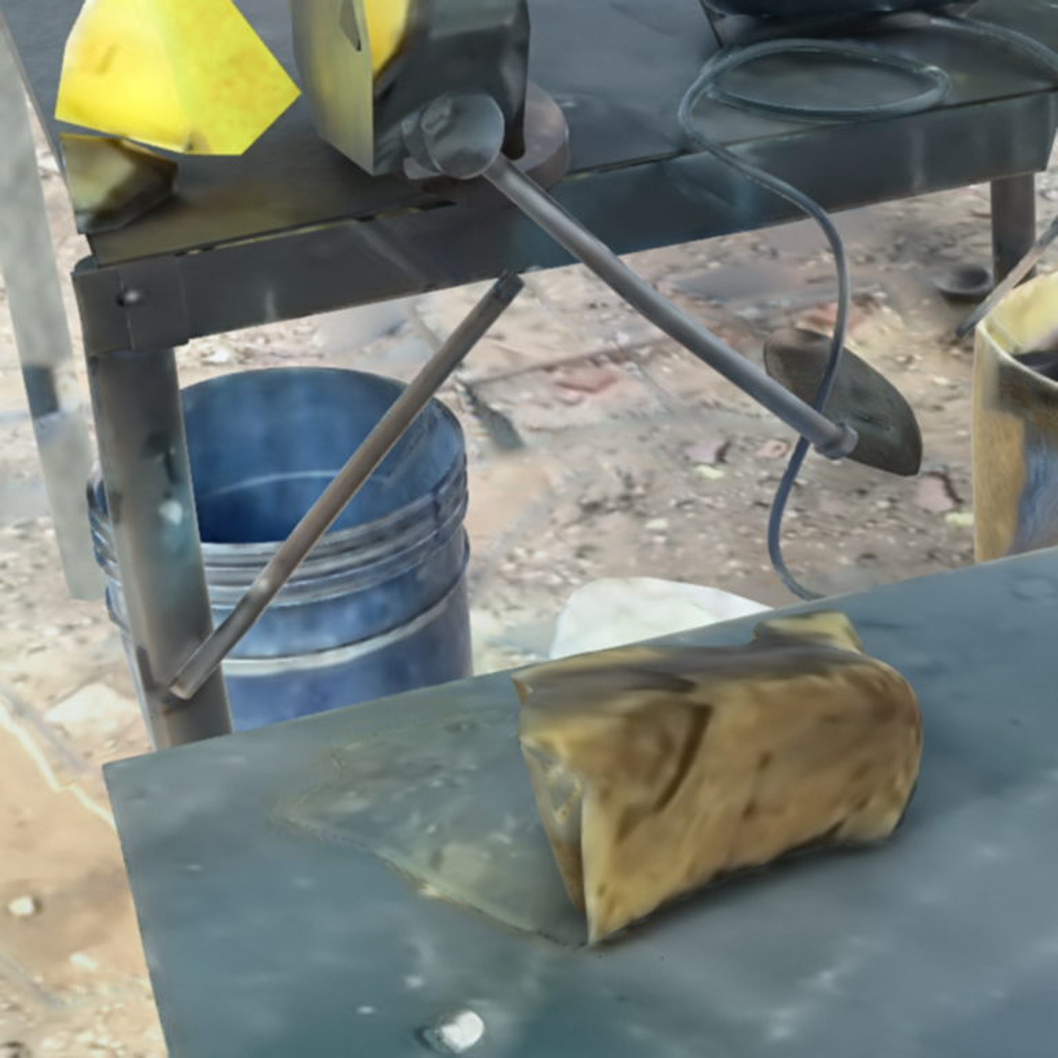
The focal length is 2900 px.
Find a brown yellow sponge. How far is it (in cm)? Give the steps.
Location: (679, 750)
Opposite edges: (540, 813), (905, 680)
Apparent size = √((905 − 540)² + (813 − 680)²) = 388 px
True size ≈ 12.7 cm
Depth = focal length × true size ÷ apparent size = 2900 × 12.7 ÷ 388 = 94.9 cm
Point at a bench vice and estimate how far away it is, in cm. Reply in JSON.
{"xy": [372, 87], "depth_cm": 139.8}
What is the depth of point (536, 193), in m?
1.436
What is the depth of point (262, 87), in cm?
156.8
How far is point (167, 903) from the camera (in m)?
0.979
